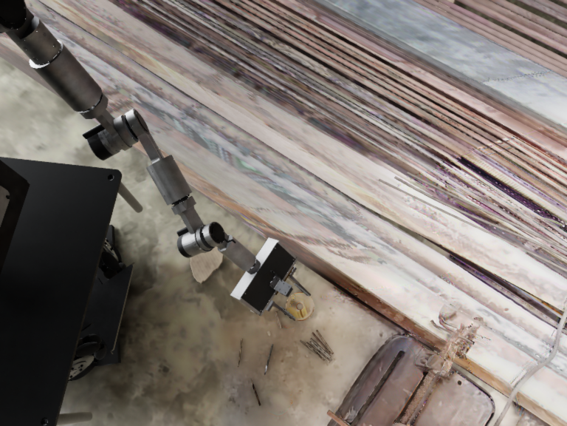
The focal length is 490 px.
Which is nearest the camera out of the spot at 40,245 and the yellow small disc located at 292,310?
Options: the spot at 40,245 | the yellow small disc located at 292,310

the spot at 40,245

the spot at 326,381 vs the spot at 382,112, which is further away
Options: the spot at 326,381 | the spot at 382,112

the spot at 382,112

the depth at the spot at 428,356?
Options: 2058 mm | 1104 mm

1104 mm

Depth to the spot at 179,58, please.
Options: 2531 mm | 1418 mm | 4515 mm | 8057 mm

1418 mm

